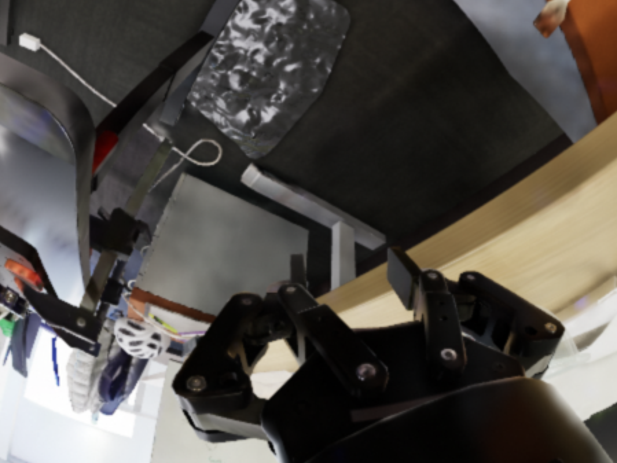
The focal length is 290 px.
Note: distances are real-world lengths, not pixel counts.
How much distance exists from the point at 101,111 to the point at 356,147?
949mm

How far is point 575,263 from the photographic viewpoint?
170 millimetres

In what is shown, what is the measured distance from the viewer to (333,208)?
116.7 centimetres

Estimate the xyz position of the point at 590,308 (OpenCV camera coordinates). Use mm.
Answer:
(285, 79, 193)

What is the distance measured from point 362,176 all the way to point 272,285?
966mm

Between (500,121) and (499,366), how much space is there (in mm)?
1011

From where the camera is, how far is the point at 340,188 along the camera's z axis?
1112mm

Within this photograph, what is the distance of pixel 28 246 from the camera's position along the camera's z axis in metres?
0.153

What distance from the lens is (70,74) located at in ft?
2.277

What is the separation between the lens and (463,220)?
0.588ft

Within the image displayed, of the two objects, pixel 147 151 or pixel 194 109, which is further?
pixel 147 151

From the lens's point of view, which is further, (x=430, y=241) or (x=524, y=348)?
(x=430, y=241)

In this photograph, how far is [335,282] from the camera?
1.034 meters

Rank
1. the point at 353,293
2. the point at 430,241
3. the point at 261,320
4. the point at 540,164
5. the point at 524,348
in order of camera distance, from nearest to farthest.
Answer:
1. the point at 524,348
2. the point at 261,320
3. the point at 430,241
4. the point at 353,293
5. the point at 540,164

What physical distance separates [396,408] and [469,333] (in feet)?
0.250

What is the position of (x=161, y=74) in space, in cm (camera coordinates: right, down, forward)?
(-27.3, -29.1, 44.7)

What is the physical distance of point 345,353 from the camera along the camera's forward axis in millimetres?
80
